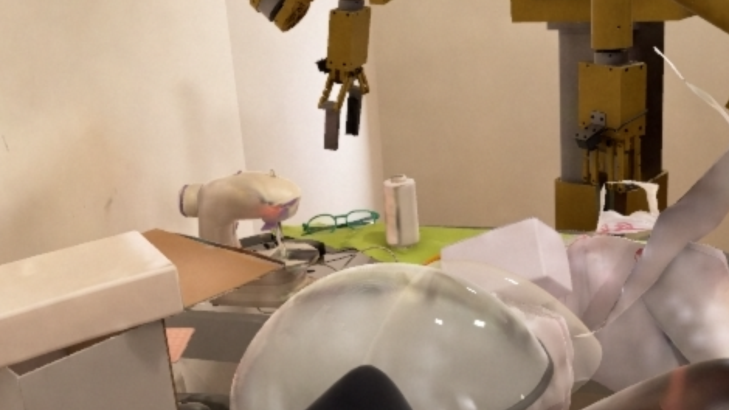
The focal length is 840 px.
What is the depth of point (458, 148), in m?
3.11
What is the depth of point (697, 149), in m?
2.84
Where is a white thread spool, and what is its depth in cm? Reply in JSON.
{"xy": [405, 227], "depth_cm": 136.3}
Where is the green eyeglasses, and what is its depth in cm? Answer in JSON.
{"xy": [328, 221], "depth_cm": 148.9}
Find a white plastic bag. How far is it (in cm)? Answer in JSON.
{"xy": [681, 320], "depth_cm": 80.4}
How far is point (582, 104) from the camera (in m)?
1.14
